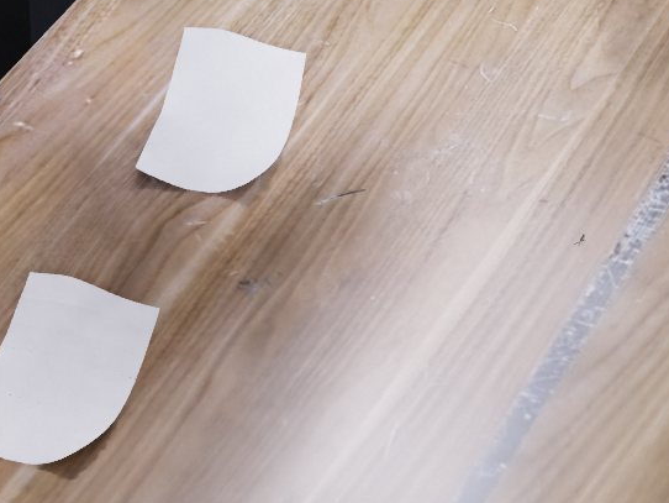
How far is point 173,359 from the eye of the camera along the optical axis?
1.834 meters

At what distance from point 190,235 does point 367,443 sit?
0.220 metres

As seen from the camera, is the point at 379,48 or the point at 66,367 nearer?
the point at 66,367

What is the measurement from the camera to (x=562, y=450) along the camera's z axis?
1796 mm

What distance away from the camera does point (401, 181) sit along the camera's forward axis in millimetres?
1955

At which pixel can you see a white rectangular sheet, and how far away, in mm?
(199, 130), 1977 mm

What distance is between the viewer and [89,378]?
1.816 meters

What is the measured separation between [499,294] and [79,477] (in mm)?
329

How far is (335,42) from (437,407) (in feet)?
1.176

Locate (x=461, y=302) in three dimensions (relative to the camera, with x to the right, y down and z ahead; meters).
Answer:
(0.088, 0.035, 1.880)

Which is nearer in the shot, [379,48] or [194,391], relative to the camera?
[194,391]

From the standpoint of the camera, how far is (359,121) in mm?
1994

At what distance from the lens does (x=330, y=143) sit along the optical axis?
1977 millimetres

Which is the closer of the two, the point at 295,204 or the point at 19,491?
the point at 19,491

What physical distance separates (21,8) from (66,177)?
2.066 feet

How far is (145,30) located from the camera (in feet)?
6.725

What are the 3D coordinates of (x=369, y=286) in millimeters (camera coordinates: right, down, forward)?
(25, 24, 1886)

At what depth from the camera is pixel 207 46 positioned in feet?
6.638
